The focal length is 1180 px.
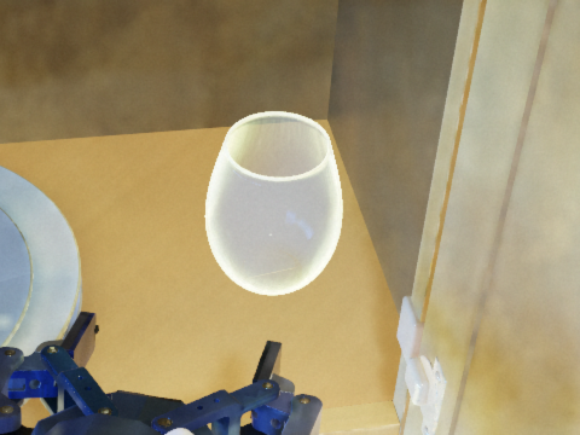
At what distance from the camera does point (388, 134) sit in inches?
30.02

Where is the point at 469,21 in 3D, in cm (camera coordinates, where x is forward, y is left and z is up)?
(53.1, -8.0, 8.8)

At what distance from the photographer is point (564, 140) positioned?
0.439 meters

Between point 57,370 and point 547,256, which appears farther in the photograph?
point 57,370

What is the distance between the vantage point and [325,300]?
30.85 inches

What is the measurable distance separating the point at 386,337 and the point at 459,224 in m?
0.215

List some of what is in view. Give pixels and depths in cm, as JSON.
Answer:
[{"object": "clear drinking glass", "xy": [266, 226], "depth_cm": 72.3}]

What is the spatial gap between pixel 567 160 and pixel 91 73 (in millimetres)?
497

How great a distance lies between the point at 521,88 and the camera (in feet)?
1.544

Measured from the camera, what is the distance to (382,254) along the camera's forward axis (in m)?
0.804

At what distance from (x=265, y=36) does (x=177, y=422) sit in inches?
17.07

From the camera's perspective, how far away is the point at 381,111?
0.775m

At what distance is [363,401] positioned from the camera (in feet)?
2.364

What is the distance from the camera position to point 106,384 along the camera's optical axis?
71.9cm

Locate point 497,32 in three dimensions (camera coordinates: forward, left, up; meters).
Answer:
(0.491, -0.086, 0.077)

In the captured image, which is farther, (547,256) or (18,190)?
(18,190)

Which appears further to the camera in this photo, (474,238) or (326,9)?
(326,9)

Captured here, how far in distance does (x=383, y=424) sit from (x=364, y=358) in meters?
0.054
